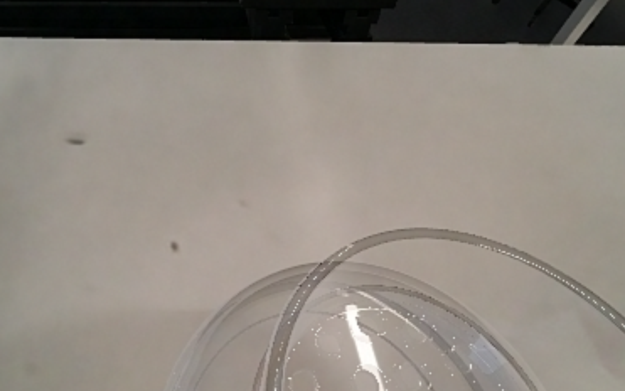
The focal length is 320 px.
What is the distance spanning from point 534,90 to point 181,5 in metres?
0.311

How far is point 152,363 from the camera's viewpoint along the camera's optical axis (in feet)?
0.275

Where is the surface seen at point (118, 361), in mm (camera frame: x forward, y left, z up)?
(82, 62, -53)

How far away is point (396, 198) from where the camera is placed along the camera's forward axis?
0.510 ft

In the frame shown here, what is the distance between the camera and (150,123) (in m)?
0.163

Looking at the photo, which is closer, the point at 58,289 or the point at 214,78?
the point at 58,289

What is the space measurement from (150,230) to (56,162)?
64mm

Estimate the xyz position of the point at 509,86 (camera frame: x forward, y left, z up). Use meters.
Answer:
(0.246, -0.120, 0.063)

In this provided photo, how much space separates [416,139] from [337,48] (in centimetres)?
10.3

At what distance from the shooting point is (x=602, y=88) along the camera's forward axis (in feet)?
0.858

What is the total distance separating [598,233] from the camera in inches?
6.37

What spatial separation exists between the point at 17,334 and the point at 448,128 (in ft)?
0.722

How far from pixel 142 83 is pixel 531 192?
8.49 inches

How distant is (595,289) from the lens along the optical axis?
5.47 inches

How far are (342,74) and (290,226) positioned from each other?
131 millimetres

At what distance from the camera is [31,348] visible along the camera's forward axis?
7.8 cm

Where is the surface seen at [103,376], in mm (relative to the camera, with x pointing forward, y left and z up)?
(78, 65, -56)

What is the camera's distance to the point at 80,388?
74mm

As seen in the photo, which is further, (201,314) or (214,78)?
(214,78)

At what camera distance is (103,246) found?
108 millimetres

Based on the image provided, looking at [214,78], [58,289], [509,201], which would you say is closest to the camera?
[58,289]

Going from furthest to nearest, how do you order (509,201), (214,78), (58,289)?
1. (214,78)
2. (509,201)
3. (58,289)
